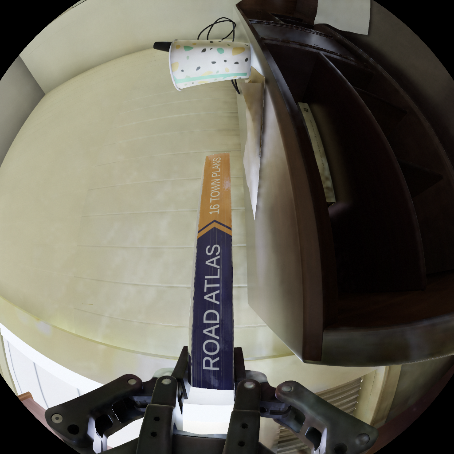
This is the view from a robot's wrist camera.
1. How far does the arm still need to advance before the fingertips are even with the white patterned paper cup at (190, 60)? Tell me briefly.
Roughly 45mm.
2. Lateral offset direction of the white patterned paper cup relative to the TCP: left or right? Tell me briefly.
Easy: left.
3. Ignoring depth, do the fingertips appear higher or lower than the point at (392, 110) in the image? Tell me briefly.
In the image, the fingertips appear lower than the point at (392, 110).
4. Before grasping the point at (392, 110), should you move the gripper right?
yes
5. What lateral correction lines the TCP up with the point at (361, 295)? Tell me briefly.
155mm to the right, more or less.
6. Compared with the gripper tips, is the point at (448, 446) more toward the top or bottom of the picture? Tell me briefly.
The point at (448, 446) is closer to the bottom edge than the gripper tips.
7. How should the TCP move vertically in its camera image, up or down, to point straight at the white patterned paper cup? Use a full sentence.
Head up to aim at the white patterned paper cup.
